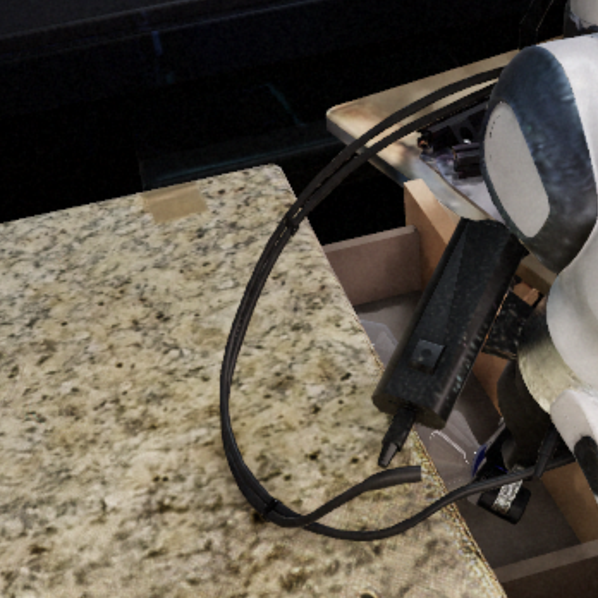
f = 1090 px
A string stretched from pixel (452, 256) to pixel (399, 549) would measure 0.170 m.
The photo places pixel (267, 373) at a depth of 0.756 m.
Measured from the camera, pixel (585, 569) is 0.683 m away.
